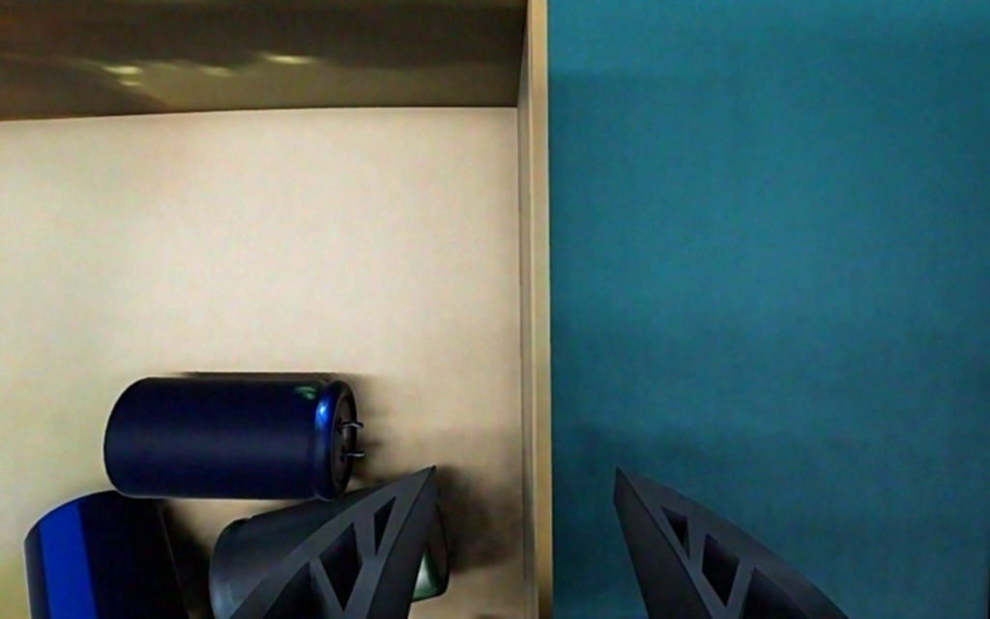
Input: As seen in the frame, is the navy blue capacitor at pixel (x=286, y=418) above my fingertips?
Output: yes
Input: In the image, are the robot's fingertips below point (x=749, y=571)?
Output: no
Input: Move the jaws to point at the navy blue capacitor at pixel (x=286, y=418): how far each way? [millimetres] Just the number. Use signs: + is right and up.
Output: -65, 12
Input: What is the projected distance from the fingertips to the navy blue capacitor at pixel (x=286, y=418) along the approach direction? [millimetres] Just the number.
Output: 21
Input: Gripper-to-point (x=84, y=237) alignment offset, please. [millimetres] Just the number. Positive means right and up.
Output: -141, 51
